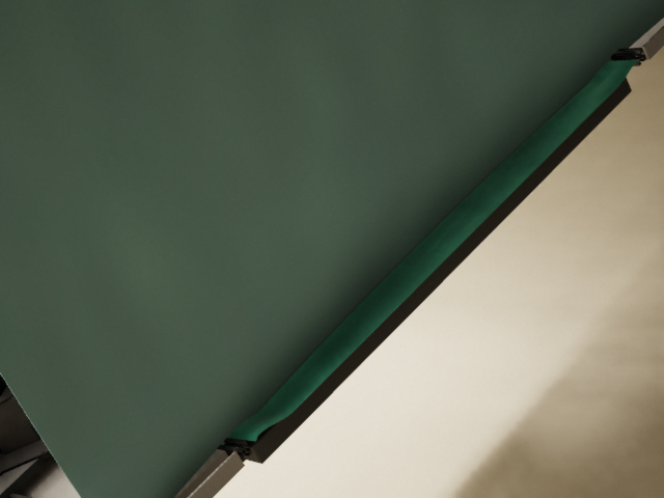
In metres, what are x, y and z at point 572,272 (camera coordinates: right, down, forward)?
(0.504, 0.049, 3.498)

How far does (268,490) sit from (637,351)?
2.573 ft

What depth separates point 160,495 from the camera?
193.6cm

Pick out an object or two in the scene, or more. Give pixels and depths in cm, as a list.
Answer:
- green tablecloth [278,410]: 204.0 cm

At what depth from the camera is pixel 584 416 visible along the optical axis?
305.1 centimetres

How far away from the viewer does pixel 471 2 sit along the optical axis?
223.3 centimetres

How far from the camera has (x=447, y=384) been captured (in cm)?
335.6

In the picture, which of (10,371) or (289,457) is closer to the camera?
(10,371)

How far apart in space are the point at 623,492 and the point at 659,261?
69.8 cm

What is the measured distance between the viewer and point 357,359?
209.8 cm

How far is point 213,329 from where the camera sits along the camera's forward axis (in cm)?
198.1

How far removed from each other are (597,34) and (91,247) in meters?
0.899

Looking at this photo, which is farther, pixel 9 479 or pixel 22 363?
pixel 9 479

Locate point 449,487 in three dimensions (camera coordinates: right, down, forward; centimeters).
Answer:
(21.6, 43.7, 306.0)

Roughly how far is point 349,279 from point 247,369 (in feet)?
0.662

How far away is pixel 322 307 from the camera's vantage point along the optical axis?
6.916 ft

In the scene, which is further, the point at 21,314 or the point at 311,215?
the point at 311,215

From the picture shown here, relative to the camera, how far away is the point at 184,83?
1.921 meters
